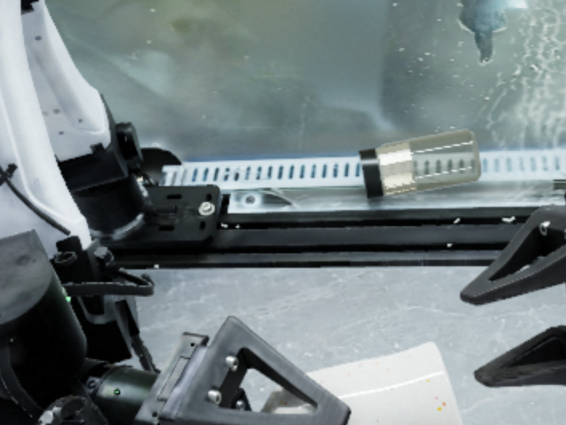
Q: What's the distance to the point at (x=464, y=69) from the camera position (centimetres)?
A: 109.8 cm
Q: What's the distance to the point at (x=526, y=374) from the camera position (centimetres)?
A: 52.9 cm
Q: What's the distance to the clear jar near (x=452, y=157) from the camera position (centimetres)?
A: 95.7 cm
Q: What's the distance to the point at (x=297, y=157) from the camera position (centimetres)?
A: 105.4 cm
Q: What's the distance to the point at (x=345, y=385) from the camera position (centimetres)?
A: 51.7 cm
